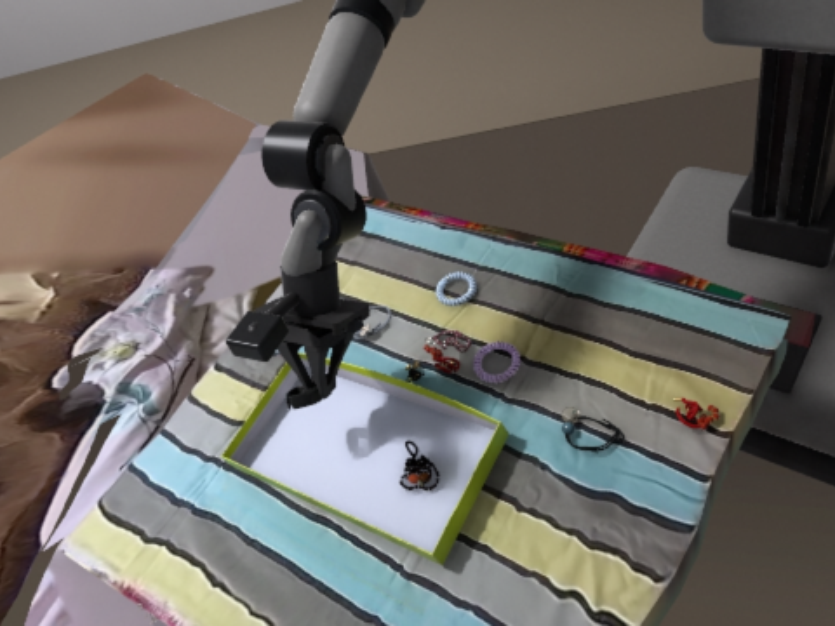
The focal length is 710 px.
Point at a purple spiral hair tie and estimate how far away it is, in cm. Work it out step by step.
Position in the image: (505, 376)
Opposite edges: (473, 361), (519, 361)
Apparent size = 519 - 473 = 46 px
True size ≈ 5.3 cm
Distance from the camera = focal length * true size / apparent size = 710 * 5.3 / 46 = 81.8 cm
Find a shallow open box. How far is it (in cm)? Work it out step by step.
Position in the image: (364, 489)
Opposite edges: (332, 514), (396, 379)
Apparent size = sqrt((396 - 332)^2 + (514 - 379)^2) = 149 px
True size ≈ 16.6 cm
Distance from the camera = focal length * true size / apparent size = 710 * 16.6 / 149 = 79.1 cm
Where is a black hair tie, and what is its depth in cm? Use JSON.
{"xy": [573, 416], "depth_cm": 73.6}
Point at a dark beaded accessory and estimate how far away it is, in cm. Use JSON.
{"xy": [414, 468], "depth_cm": 74.1}
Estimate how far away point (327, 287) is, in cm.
70.7
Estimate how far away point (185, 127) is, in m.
1.423
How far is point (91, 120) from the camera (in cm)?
149.0
